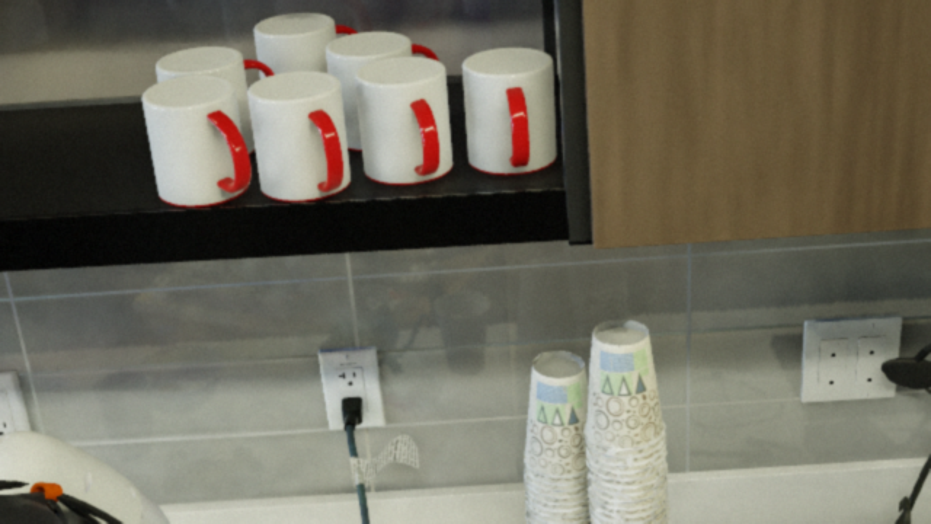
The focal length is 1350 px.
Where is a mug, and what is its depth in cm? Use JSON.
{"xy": [511, 111], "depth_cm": 116.9}
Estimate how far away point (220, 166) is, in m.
1.195
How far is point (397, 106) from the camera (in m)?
1.186
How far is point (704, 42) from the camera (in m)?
1.107
